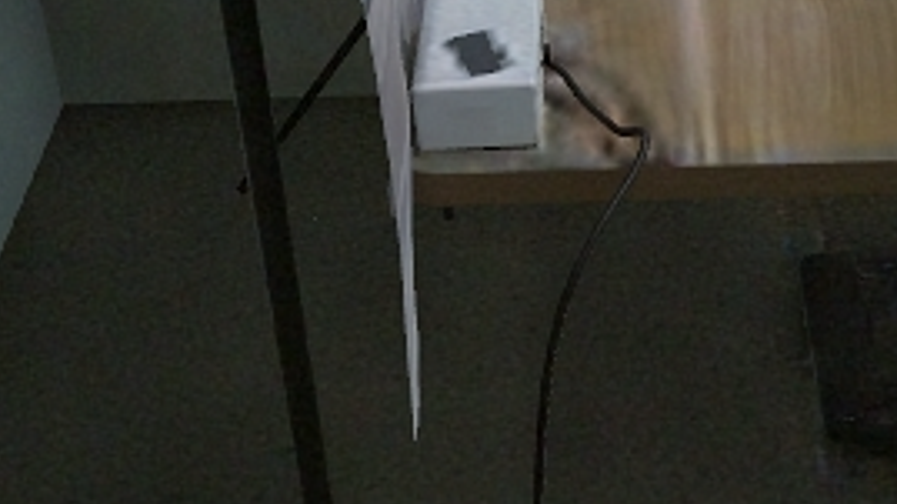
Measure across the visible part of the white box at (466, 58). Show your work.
Real size ≈ 7.4 cm
Opposite edges: (417, 58), (543, 58)
Apparent size = 543 - 417 = 126 px
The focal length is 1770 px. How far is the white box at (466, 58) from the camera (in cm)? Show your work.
Distance = focal length · real size / apparent size = 1770 · 7.4 / 126 = 104.0 cm
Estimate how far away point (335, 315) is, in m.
2.288
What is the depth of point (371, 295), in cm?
231.9
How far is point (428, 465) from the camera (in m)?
2.049
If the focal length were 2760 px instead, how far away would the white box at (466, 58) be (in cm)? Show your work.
Distance = focal length · real size / apparent size = 2760 · 7.4 / 126 = 162.1 cm
